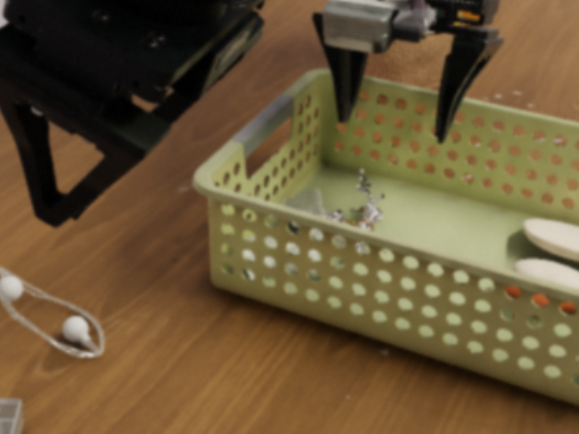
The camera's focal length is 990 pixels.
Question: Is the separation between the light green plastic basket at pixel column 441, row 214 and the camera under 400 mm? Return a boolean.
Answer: False

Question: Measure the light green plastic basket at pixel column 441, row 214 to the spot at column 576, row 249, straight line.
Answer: 112 mm

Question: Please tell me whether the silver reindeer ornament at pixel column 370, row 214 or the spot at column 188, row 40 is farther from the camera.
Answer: The silver reindeer ornament at pixel column 370, row 214

